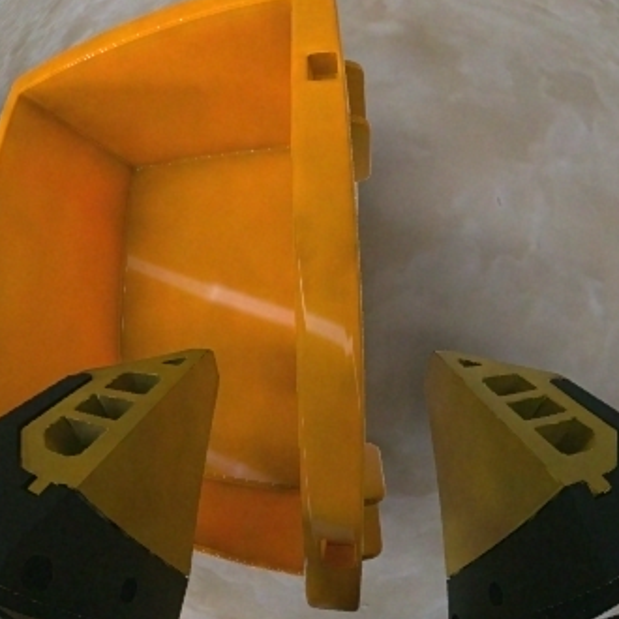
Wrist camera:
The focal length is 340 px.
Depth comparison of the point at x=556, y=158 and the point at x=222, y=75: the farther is the point at x=556, y=158.
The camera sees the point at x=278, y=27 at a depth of 6 centimetres.
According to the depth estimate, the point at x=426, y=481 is 12 centimetres from the camera.
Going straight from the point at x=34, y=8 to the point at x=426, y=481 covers 57 centimetres.
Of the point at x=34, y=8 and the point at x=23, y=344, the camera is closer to the point at x=23, y=344.
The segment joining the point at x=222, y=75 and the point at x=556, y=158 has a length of 14 centimetres.
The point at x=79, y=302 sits 12 centimetres from the camera.
